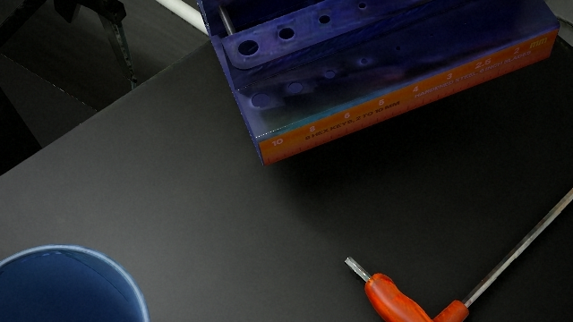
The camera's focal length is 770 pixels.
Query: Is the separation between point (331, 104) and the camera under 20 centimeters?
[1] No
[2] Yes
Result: 1
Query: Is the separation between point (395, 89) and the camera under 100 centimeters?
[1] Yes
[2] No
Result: 1
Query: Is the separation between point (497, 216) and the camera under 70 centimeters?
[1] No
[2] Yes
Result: 2
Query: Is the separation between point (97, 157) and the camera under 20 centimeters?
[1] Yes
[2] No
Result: 2
